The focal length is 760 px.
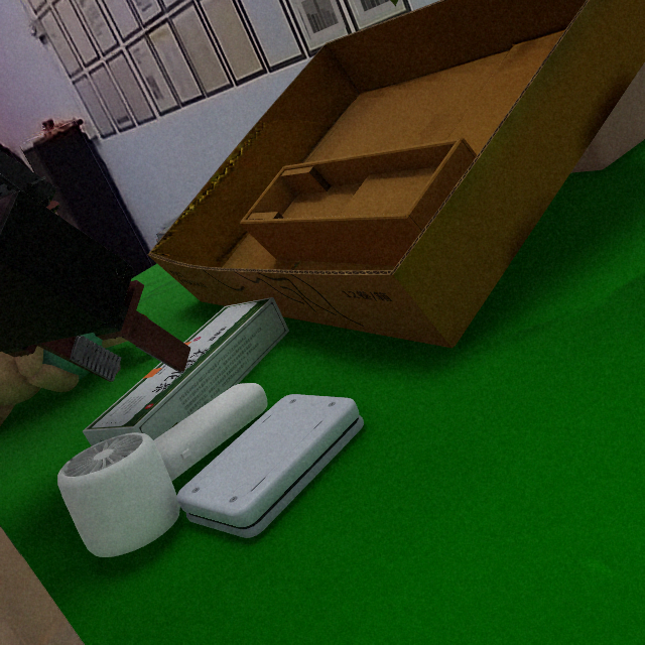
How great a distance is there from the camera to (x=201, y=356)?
592 millimetres

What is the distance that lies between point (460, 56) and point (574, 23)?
273 millimetres

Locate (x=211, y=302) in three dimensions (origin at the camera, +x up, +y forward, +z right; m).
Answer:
(0.022, 0.841, -0.123)

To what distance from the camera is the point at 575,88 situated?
1.766ft

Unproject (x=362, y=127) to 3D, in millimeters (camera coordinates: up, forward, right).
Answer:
(223, 869, 46)

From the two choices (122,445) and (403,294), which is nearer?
(122,445)

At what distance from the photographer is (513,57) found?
2.351 ft

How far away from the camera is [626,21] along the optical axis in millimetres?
558

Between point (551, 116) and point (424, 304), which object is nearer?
point (424, 304)

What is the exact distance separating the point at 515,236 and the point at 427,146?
0.107 meters

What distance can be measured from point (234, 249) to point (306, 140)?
16.6 cm

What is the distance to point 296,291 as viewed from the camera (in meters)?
0.601

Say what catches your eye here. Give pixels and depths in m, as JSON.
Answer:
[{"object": "white handheld fan", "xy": [123, 484], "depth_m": 0.418}]

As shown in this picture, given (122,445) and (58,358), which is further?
(58,358)

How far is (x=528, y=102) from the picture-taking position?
514mm

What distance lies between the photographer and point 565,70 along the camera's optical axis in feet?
1.738

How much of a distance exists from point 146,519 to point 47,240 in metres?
0.168

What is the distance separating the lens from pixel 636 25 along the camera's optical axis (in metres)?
0.564
